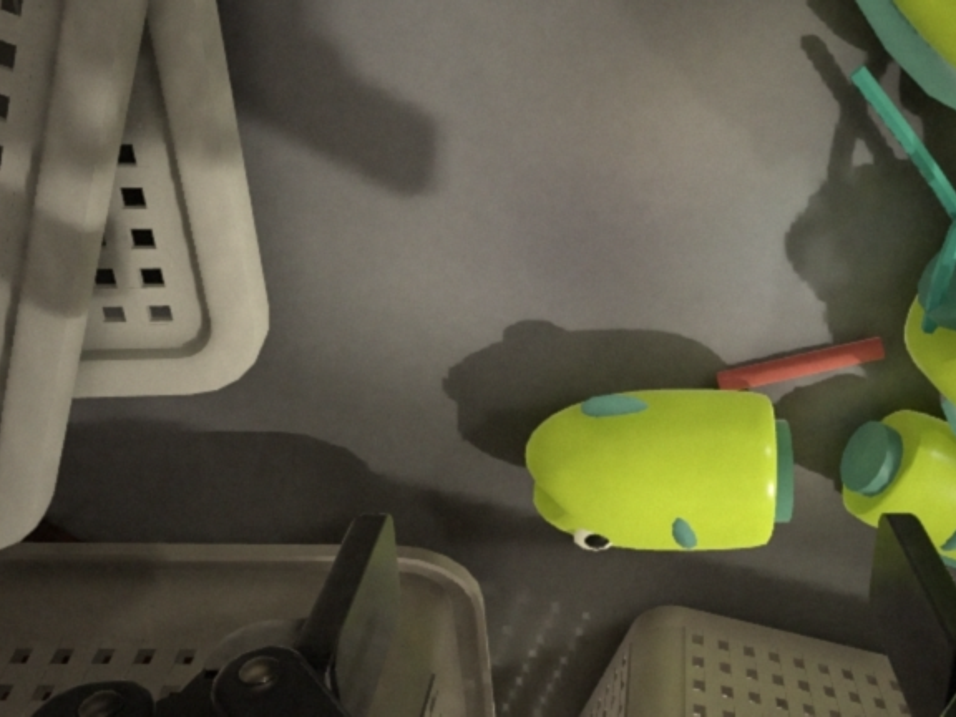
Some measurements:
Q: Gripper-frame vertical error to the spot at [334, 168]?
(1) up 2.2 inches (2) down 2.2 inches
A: 1
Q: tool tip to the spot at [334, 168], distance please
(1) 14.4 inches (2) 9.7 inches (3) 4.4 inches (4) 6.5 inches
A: 3
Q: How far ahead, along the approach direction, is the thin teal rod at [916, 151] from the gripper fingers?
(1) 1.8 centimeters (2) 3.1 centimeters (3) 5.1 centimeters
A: 3
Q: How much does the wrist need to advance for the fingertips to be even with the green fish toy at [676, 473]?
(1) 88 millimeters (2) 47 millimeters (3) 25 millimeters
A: 2
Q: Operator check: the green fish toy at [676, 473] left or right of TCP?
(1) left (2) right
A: 2
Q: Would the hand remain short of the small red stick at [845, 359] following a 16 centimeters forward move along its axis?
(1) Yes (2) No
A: 2
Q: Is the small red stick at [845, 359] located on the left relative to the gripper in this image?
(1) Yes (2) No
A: 2
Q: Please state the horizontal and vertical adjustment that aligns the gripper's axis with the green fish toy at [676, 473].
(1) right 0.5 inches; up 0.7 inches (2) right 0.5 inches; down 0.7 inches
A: 2
